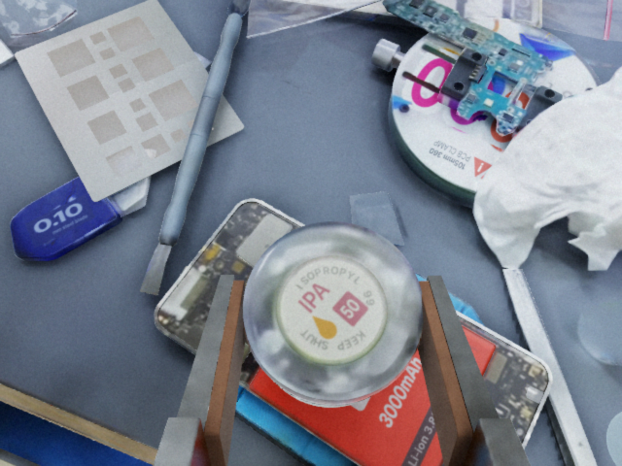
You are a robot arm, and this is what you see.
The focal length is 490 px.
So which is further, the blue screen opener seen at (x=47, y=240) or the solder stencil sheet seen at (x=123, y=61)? Of the blue screen opener seen at (x=47, y=240) and the solder stencil sheet seen at (x=123, y=61), the one farther from the camera is the solder stencil sheet.
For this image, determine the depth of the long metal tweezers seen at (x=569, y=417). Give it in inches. From the viewpoint of this photo, the long metal tweezers seen at (x=569, y=417) is 7.8 inches away.
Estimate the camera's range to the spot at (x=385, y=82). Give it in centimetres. The spot at (x=385, y=82) is at a depth of 26.3 centimetres.
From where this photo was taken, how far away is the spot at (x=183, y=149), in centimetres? The distance between the lens and the spot at (x=183, y=149) is 24.4 centimetres.
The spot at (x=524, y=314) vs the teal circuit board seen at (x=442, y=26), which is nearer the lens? Out of the spot at (x=524, y=314) and the teal circuit board seen at (x=442, y=26), closest to the camera is the spot at (x=524, y=314).
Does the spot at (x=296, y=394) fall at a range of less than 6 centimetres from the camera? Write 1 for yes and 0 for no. 0
